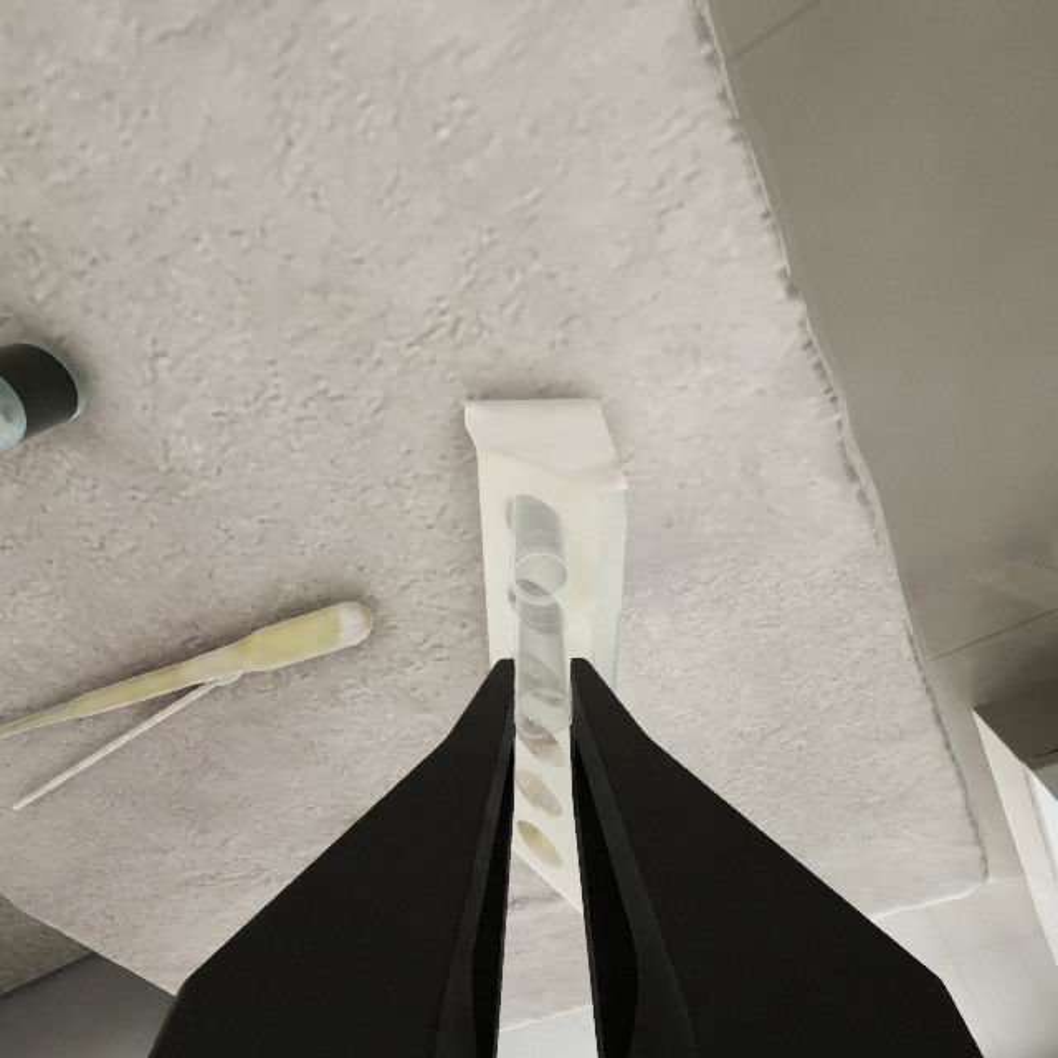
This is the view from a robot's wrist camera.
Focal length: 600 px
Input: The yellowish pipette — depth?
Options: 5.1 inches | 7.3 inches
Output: 7.3 inches
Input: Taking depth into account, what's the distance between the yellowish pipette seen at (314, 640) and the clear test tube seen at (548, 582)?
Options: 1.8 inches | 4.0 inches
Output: 4.0 inches
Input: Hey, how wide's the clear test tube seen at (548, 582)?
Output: 0.4 inches.
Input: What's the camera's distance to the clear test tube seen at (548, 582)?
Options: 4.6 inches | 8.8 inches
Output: 4.6 inches
